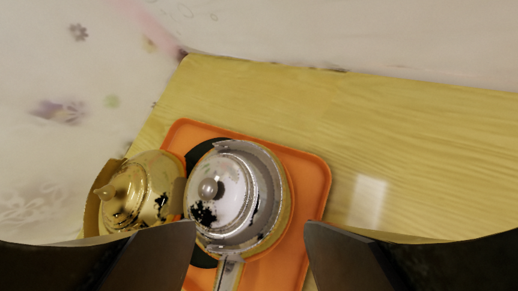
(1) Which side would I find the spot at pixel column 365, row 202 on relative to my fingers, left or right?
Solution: Right, that's it.
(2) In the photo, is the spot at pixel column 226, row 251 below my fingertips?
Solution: Yep.
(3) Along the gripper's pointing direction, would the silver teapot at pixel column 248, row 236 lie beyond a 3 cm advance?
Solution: yep
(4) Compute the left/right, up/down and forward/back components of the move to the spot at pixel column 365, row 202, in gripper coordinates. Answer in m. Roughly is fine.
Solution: Move the gripper 0.13 m right, 0.08 m down and 0.10 m forward.
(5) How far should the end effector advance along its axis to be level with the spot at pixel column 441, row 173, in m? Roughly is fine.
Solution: 0.09 m in the pointing direction.
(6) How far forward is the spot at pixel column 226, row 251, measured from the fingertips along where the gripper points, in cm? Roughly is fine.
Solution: Approximately 4 cm.
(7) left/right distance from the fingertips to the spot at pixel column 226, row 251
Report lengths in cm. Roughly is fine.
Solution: Around 2 cm left.
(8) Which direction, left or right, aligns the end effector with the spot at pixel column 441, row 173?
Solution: Should be right.
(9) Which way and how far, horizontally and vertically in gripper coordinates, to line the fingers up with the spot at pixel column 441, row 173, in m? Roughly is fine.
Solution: Move 0.20 m right and 0.04 m down.
